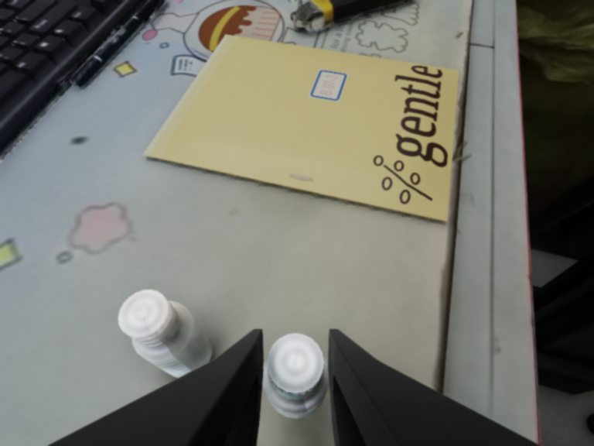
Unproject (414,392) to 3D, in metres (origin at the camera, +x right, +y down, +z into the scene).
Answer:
(0.020, 0.029, 0.061)

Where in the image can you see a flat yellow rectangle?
[343, 118]

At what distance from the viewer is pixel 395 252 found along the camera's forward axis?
0.205m

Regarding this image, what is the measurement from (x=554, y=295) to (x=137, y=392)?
0.669 m

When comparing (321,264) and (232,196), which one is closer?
(321,264)

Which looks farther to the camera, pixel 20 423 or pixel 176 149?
pixel 176 149

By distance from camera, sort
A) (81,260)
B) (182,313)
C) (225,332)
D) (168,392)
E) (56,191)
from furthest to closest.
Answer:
(56,191) > (81,260) > (225,332) > (182,313) > (168,392)

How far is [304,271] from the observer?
19.9 centimetres

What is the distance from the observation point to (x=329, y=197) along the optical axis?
8.90 inches

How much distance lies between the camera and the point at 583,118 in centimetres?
66.6

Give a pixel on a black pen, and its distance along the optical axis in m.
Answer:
(111, 45), 0.304 m

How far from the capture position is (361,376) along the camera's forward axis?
0.069 m

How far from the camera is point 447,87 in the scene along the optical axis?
273mm

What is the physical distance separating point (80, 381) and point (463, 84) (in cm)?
31.5

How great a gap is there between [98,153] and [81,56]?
0.362ft

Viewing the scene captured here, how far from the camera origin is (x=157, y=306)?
0.129 metres

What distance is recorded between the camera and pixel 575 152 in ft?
2.394

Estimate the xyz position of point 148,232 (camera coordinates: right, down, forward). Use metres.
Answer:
(-0.087, 0.006, 0.214)

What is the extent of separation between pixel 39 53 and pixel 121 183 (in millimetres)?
150

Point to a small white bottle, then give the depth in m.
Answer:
(304, 368), 0.109 m
